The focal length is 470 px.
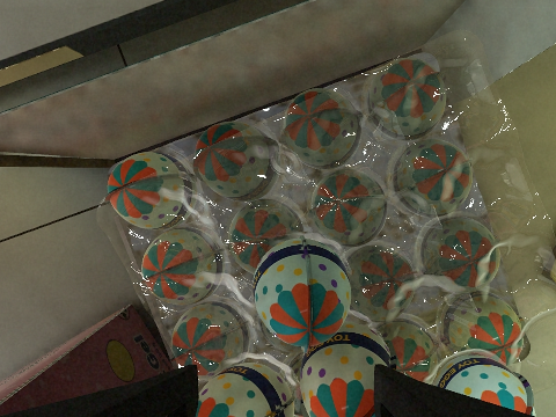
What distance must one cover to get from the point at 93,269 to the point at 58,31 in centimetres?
16.5

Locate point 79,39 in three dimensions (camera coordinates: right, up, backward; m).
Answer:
(-0.110, 0.094, -0.270)

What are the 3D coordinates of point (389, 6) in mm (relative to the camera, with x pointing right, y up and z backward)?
(48, 87, -197)

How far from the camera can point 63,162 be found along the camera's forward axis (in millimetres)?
269

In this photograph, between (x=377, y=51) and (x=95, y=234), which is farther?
(x=95, y=234)

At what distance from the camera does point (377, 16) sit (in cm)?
20.7

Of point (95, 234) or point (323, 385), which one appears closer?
point (323, 385)

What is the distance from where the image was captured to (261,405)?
225 millimetres

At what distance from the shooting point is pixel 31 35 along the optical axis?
269 mm

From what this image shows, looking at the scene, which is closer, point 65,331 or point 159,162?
point 159,162

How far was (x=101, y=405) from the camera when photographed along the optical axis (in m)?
0.10

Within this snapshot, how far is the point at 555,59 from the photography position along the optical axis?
1.049 ft

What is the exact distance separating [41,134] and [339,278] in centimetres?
14.8

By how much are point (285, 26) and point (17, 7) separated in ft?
0.58

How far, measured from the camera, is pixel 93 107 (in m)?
0.20

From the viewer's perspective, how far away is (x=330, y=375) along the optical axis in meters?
0.21

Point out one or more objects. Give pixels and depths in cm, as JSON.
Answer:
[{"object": "toy egg", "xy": [319, 306], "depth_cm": 20.2}]
